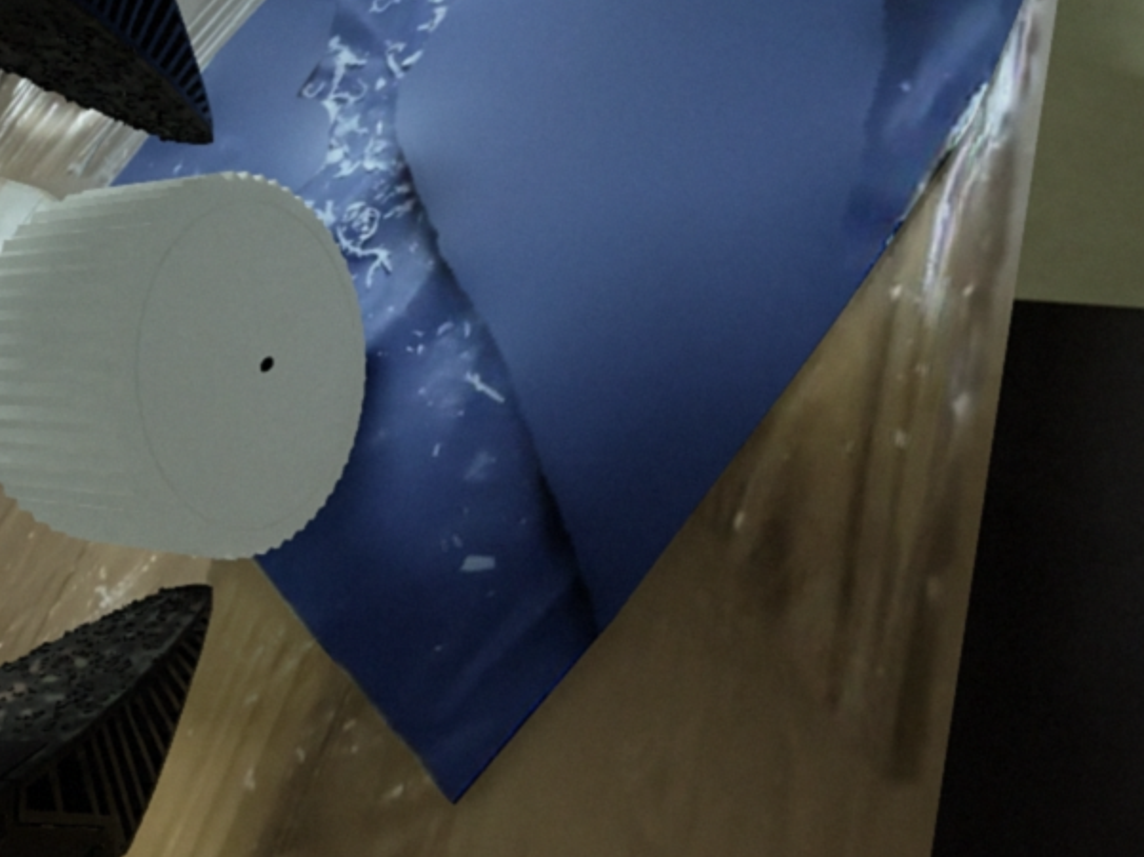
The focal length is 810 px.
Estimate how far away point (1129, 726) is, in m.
0.516
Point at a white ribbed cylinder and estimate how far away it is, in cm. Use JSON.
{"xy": [193, 400], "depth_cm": 16.6}
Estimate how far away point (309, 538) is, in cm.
21.4
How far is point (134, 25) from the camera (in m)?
0.136
